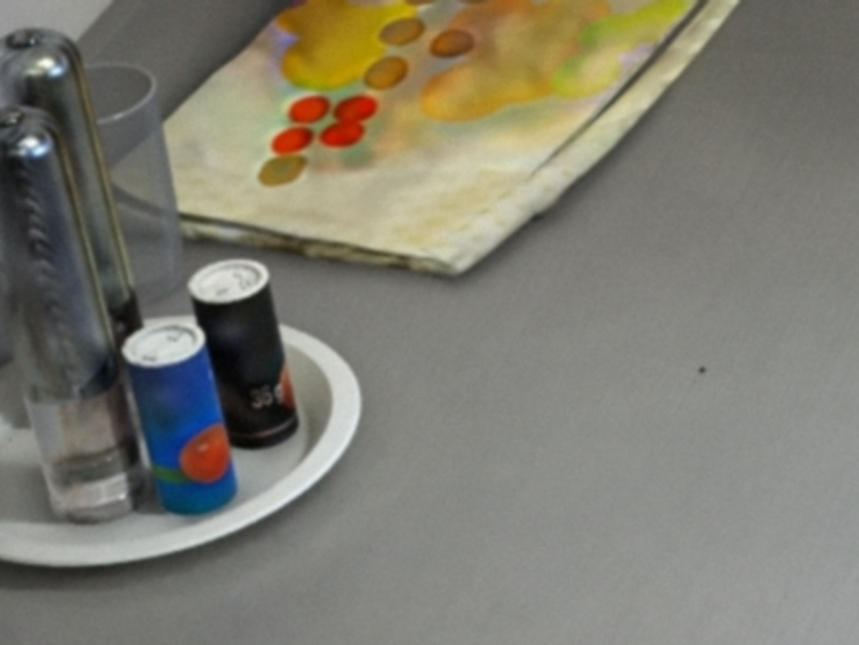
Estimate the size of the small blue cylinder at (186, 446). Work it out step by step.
Actual size ≈ 9.8 cm
Edge pixels: (158, 324), (202, 515)
Apparent size = sqrt((202 - 158)^2 + (515 - 324)^2) = 196 px
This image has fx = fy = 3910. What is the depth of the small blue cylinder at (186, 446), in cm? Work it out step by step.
Distance from the camera = focal length * actual size / apparent size = 3910 * 9.8 / 196 = 195.5 cm
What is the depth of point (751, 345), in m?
2.05
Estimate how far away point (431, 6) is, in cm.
237.5
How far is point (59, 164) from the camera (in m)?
1.86
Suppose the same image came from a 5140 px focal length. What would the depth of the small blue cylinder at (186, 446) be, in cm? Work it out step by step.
Distance from the camera = focal length * actual size / apparent size = 5140 * 9.8 / 196 = 257.0 cm
